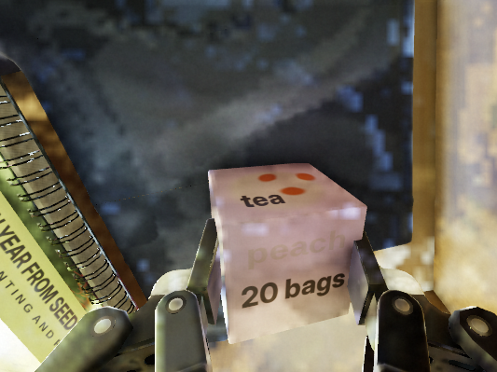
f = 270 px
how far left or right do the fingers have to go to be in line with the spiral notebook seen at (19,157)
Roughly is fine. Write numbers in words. left twelve centimetres
